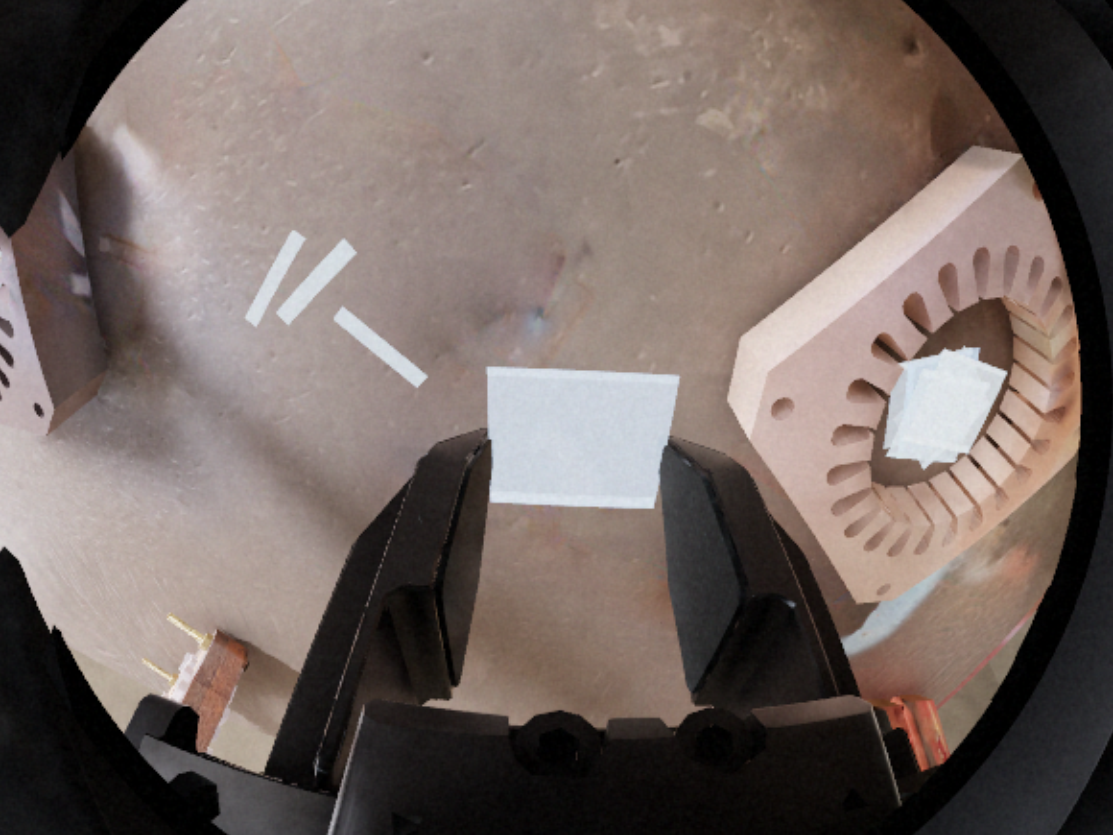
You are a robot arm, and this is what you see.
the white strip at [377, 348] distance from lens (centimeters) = 14
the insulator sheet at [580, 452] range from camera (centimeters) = 10
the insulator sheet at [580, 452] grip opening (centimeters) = 4
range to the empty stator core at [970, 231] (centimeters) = 8
